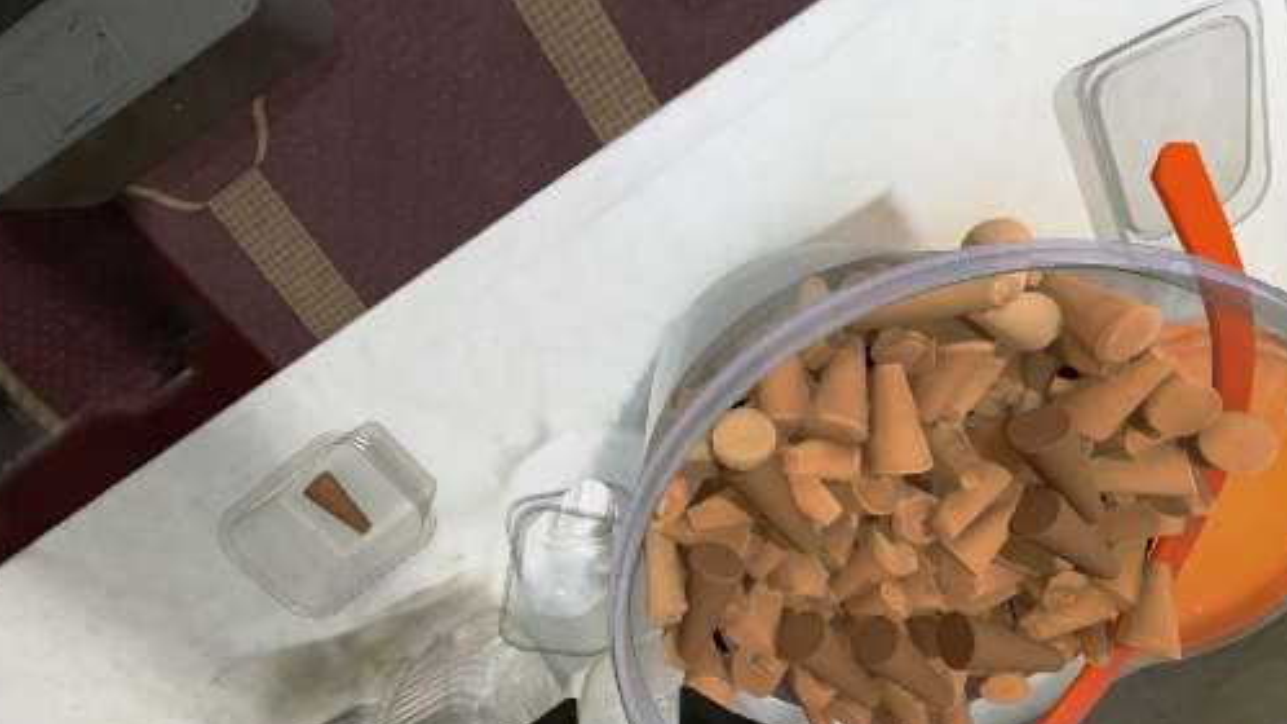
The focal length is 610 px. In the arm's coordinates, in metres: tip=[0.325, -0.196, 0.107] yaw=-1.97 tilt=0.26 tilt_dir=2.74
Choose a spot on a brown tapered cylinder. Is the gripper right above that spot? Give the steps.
Brown tapered cylinder: at (706, 603)
Spot straight below the gripper: (627, 668)
Error right in the picture ≈ 0.023 m
Error up in the picture ≈ 0.005 m
Picture right, in the arm's axes = (cos(yaw), sin(yaw)) = (cos(-1.97), sin(-1.97)) = (-0.389, -0.921)
Picture up, in the arm's axes = (-sin(yaw), cos(yaw)) = (0.921, -0.389)
Move = error right * picture right + error up * picture up = 0.023 * (-0.389, -0.921) + 0.005 * (0.921, -0.389) = (-0.004, -0.023) m
New position = tip + move = (0.325, -0.196) + (-0.004, -0.023) = (0.321, -0.219) m
Length of the move = sqrt((-0.004)^2 + (-0.023)^2) = 0.023 m
Lined up (within 0.02 m)? 0.023 >= 0.02, so no
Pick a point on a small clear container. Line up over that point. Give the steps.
Small clear container: at (316, 544)
Spot straight below the gripper: (627, 668)
Error right in the picture ≈ -0.176 m
Error up in the picture ≈ -0.073 m (measured in the arm's xy plane; from this camera angle, the point appears above the landing spot)
Picture right, in the arm's axes = (cos(yaw), sin(yaw)) = (cos(-1.97), sin(-1.97)) = (-0.389, -0.921)
Picture up, in the arm's axes = (-sin(yaw), cos(yaw)) = (0.921, -0.389)
Move = error right * picture right + error up * picture up = -0.176 * (-0.389, -0.921) + (-0.073) * (0.921, -0.389) = (0.001, 0.190) m
New position = tip + move = (0.325, -0.196) + (0.001, 0.190) = (0.326, -0.006) m
Length of the move = sqrt(0.001^2 + 0.190^2) = 0.190 m
Lined up before the move (within 0.02 m)? 0.190 >= 0.02, so no
